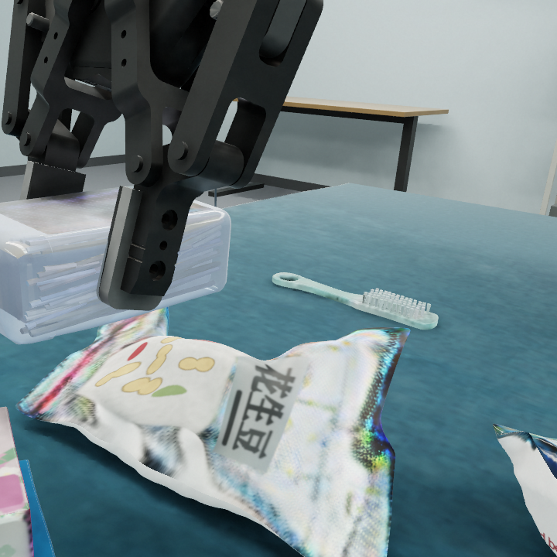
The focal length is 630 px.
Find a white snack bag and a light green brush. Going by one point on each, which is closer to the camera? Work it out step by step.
White snack bag: at (261, 436), depth ≈ 27.8 cm
Light green brush: at (411, 317), depth ≈ 53.1 cm
Depths: 27.8 < 53.1
Closer to the camera: white snack bag
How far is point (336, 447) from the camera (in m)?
0.278
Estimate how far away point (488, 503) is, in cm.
31.3
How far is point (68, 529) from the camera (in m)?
0.281
